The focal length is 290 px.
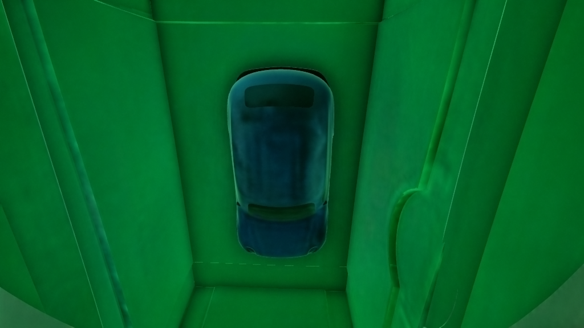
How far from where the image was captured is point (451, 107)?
0.054 metres

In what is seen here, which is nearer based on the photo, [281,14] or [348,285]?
[281,14]

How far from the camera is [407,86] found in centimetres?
6.9

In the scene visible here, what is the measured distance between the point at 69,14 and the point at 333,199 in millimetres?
92

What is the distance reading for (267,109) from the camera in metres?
0.079

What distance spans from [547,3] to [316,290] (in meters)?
0.125

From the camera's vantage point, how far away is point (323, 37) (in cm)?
9.1

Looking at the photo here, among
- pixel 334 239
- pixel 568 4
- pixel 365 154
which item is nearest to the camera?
pixel 568 4

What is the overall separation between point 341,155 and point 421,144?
4.6cm

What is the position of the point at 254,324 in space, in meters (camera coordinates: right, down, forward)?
(-0.015, 0.064, 0.117)

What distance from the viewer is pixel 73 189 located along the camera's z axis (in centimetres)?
6.0

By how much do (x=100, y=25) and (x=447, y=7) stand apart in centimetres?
7.2

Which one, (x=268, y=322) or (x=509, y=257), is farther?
(x=268, y=322)

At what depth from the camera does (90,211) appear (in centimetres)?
6.5

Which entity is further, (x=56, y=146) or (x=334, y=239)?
(x=334, y=239)

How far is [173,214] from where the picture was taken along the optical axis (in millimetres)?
106

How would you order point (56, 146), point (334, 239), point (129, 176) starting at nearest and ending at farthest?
point (56, 146)
point (129, 176)
point (334, 239)

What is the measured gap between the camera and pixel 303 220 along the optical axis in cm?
9.8

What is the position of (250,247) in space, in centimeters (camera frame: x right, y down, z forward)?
(-1.5, 3.0, 10.5)

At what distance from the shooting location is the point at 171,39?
0.092m

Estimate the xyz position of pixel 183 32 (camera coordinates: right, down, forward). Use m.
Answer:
(-0.034, -0.041, 0.091)

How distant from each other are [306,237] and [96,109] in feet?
0.234

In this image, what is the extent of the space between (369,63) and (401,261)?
2.38 inches
